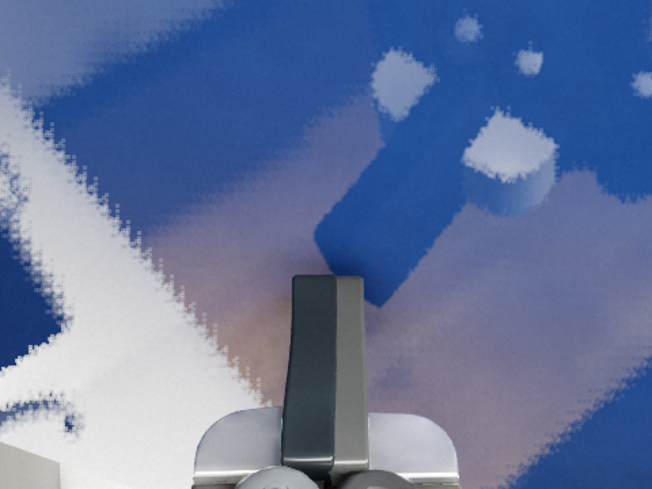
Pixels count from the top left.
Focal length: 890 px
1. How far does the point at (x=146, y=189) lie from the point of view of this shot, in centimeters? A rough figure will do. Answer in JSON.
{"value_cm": 15}
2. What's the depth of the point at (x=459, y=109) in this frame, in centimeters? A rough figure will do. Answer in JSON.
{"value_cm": 10}
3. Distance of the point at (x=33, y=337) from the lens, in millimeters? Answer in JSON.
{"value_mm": 223}
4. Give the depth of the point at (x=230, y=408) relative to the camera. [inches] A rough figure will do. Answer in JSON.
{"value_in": 8}
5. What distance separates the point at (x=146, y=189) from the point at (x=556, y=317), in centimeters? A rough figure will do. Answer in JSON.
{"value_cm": 7}
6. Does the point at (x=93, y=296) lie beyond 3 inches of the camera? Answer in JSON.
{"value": true}
